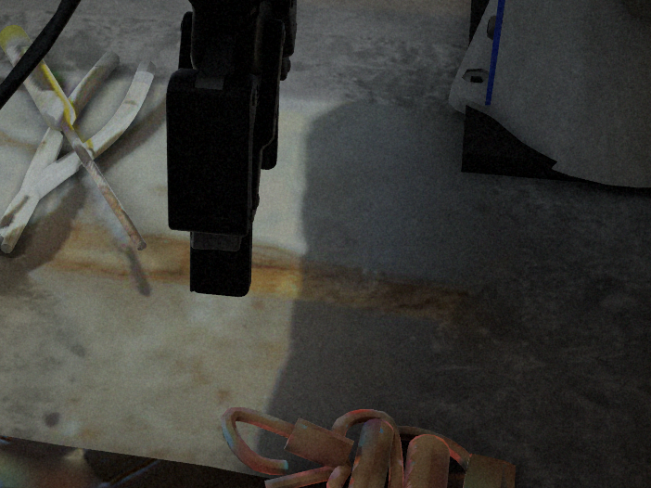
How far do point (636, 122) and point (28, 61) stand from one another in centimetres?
46.4

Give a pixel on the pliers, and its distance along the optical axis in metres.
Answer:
(46, 173), 0.981 metres

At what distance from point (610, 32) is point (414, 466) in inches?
10.78

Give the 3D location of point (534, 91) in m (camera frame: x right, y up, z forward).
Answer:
(0.109, 0.080, 1.006)

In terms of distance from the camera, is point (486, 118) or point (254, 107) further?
point (486, 118)

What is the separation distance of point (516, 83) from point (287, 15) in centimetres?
34.8

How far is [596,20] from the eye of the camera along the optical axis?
96.6 centimetres

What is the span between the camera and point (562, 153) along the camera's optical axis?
1004 mm

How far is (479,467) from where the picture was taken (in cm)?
82.8

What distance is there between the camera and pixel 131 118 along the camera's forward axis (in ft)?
3.385

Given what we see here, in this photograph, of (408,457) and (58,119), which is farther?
(58,119)

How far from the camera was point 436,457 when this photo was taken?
2.668ft

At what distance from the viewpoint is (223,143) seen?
2.051ft

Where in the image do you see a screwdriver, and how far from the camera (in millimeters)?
(56, 115), 1005 millimeters

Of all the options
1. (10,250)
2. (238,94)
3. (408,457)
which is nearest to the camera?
(238,94)

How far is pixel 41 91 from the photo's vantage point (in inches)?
40.21

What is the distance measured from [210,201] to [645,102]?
399mm

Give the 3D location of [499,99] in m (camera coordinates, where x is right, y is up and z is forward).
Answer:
(0.093, 0.077, 1.029)

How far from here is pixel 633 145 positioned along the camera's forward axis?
3.250ft
